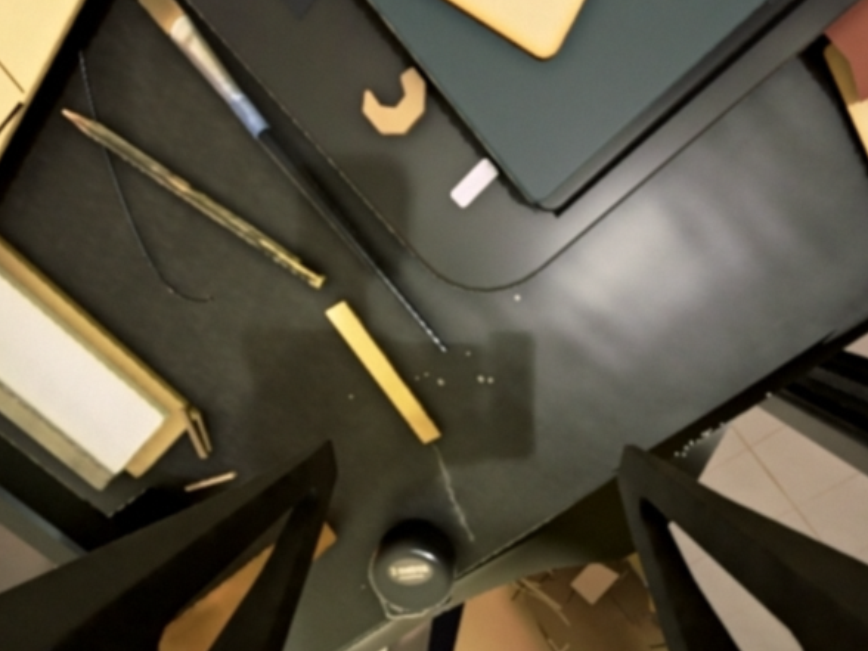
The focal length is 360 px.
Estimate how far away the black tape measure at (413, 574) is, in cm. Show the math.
Physical size ≈ 5.6 cm
Edge pixels: (410, 522), (417, 615)
Size in the image = √((417 − 410)² + (615 − 522)²) = 93 px
Depth = focal length × physical size / size in the image = 360 × 5.6 / 93 = 21.7 cm
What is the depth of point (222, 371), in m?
0.201
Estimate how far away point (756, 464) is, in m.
0.990
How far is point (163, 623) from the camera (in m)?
0.054
